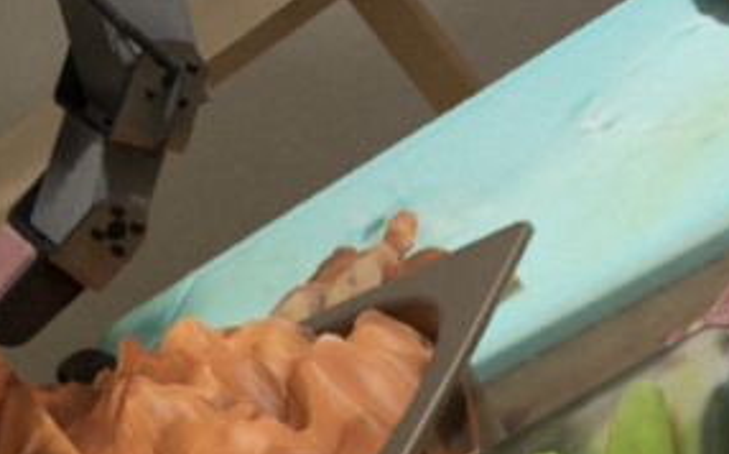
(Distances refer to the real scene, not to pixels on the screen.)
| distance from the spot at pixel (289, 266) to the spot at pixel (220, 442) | 372 mm. |
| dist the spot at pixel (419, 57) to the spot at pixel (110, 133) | 1974 mm. |
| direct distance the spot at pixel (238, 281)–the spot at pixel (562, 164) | 255 mm. |
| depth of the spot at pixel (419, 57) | 2401 mm. |
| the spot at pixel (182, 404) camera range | 495 mm. |
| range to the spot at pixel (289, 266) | 849 mm. |
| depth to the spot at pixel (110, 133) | 446 mm. |
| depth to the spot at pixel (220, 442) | 479 mm. |
